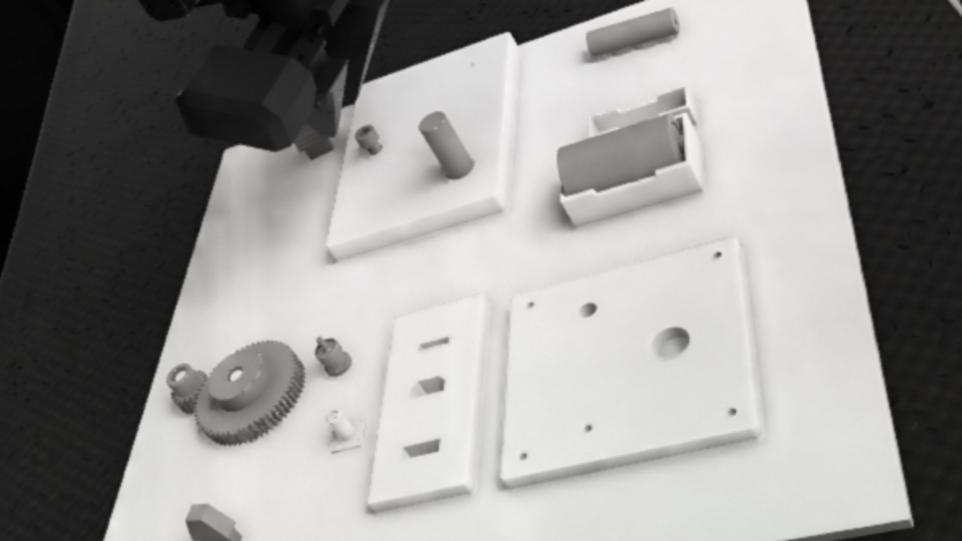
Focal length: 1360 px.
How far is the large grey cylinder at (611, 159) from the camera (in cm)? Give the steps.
Real size: about 6.2 cm
Endpoints: (560, 175), (684, 137)
Size in pixels = sqrt((684 - 560)^2 + (175 - 137)^2) = 130 px
Depth = focal length * real size / size in pixels = 1360 * 6.2 / 130 = 64.9 cm
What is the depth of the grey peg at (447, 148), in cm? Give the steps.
Real size: about 4.0 cm
Endpoints: (427, 114), (464, 176)
Size in pixels = sqrt((464 - 427)^2 + (176 - 114)^2) = 72 px
Depth = focal length * real size / size in pixels = 1360 * 4.0 / 72 = 75.6 cm
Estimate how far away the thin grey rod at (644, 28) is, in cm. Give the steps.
Real size: about 5.2 cm
Endpoints: (587, 45), (678, 19)
Size in pixels = sqrt((678 - 587)^2 + (45 - 19)^2) = 95 px
Depth = focal length * real size / size in pixels = 1360 * 5.2 / 95 = 74.4 cm
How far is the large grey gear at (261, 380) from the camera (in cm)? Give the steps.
Real size: about 6.2 cm
Endpoints: (207, 435), (292, 350)
Size in pixels = sqrt((292 - 207)^2 + (435 - 350)^2) = 120 px
Depth = focal length * real size / size in pixels = 1360 * 6.2 / 120 = 70.3 cm
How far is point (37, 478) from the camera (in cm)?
77.3
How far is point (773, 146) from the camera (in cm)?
65.5
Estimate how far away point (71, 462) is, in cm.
77.0
